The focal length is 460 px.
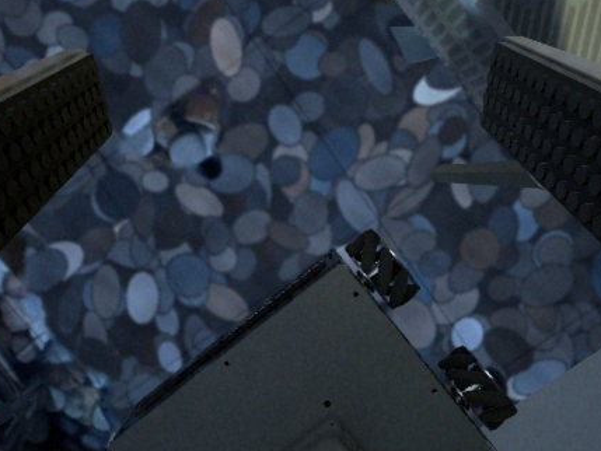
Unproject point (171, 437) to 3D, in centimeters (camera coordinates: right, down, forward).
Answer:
(-23.7, 39.1, 84.7)

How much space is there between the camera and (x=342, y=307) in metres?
0.822

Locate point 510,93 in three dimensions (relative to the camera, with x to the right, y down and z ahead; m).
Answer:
(0.045, -0.028, 0.098)

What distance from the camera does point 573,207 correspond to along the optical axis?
0.077 meters

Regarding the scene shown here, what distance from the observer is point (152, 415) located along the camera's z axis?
842mm

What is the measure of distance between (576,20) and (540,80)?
545mm

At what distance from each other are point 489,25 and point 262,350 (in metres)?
0.621

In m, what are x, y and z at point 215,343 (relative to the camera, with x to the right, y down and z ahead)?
(-0.183, 0.254, 0.986)

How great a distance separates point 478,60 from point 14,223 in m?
0.552

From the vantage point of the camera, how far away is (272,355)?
0.831 metres

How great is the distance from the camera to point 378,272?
953mm

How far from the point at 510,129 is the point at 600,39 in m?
0.544

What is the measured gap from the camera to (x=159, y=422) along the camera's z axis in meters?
0.844

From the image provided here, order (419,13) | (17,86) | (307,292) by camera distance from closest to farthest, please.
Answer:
(17,86) → (419,13) → (307,292)

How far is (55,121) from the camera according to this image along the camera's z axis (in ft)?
0.290

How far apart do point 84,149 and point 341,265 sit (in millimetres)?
728

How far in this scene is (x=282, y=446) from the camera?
85.1 centimetres

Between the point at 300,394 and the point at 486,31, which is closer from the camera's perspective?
the point at 486,31

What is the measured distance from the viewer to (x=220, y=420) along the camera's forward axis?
33.24 inches

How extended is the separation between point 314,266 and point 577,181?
0.880 metres

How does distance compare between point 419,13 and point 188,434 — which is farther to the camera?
point 188,434

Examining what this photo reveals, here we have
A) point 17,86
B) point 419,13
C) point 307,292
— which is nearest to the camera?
point 17,86

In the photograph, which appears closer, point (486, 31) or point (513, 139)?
point (513, 139)
